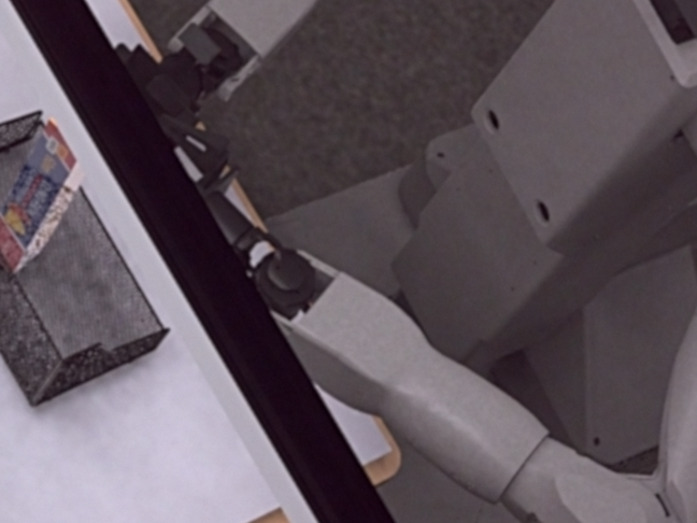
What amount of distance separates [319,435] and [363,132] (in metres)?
2.678

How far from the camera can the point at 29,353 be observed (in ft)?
15.126

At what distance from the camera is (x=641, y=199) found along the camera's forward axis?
14.969ft

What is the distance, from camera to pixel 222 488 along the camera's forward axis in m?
4.617

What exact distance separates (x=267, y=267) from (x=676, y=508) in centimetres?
49.2

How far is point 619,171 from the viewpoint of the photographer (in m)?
4.388

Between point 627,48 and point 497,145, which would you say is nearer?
point 627,48

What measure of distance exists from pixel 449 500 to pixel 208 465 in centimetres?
60.4

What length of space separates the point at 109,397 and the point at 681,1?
2.930 feet

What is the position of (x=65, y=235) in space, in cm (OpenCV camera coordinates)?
(-32.6, -3.0, 467.0)

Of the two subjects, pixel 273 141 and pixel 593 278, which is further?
pixel 273 141

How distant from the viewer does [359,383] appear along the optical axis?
4215mm

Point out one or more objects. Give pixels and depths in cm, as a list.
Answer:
- black wire mesh basket [140, 348]: 460.5 cm

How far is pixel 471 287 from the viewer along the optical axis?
4859 millimetres

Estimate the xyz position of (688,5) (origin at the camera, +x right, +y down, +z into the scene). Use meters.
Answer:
(0.344, -0.258, 4.113)

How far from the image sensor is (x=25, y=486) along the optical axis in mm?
4543

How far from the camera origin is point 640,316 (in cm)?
511.8
